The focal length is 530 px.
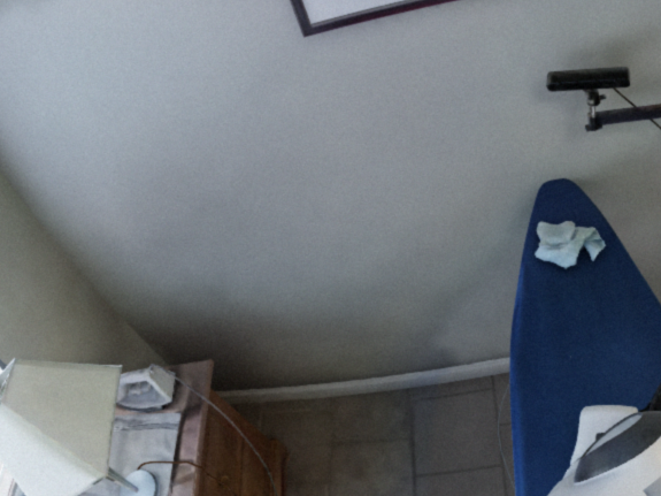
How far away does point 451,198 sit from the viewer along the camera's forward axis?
1.290m

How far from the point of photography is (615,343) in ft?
2.912

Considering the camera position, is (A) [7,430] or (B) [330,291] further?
(B) [330,291]

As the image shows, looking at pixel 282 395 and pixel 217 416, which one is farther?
pixel 282 395

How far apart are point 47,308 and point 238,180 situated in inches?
30.51

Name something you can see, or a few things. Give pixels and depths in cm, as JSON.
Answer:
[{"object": "table lamp", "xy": [56, 429], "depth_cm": 92.2}, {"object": "cloth", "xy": [560, 242], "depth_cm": 102.0}]

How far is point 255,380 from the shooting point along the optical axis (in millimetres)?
2061

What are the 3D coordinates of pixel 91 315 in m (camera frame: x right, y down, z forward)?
(-0.817, 0.249, 1.676)

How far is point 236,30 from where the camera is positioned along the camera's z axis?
3.299 feet

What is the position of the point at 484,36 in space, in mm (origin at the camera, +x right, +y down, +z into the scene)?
(308, -424, 965)

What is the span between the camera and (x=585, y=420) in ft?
1.667

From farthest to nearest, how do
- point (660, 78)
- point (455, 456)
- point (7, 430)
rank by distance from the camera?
point (455, 456) → point (660, 78) → point (7, 430)

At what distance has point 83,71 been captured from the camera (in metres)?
1.101

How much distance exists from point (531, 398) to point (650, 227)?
773 millimetres

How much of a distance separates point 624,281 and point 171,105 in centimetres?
107.1

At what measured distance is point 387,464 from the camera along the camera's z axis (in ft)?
5.946

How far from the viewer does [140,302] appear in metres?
1.741

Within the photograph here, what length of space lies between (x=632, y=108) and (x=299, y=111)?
727 mm
